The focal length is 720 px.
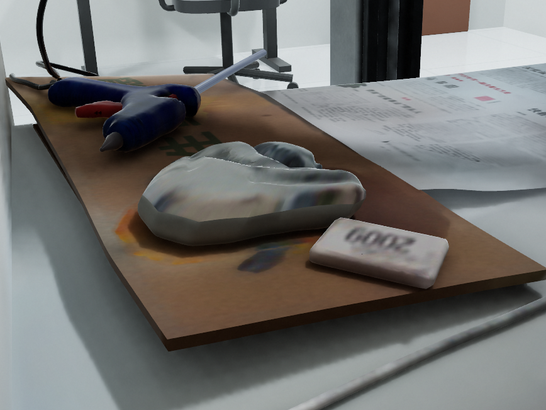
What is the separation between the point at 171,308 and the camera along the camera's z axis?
290 mm

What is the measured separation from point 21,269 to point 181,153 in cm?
13.1

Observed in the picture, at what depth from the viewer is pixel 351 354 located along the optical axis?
299 mm

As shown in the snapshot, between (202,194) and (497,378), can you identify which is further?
(202,194)

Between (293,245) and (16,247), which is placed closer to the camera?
(293,245)

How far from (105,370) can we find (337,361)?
94mm

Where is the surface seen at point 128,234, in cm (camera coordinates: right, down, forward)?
(-7.0, 1.4, 35.0)

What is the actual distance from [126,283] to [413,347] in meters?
0.124

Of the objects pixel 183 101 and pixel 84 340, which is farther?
pixel 183 101

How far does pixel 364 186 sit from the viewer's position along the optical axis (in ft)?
1.394

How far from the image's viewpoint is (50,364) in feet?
0.978

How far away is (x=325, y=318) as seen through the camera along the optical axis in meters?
0.297

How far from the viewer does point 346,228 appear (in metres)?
0.352

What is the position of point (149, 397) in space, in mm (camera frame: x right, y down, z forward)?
(-47, 73, 277)

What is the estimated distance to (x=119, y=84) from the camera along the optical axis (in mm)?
527

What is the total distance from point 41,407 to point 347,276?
137mm

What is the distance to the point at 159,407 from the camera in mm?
272
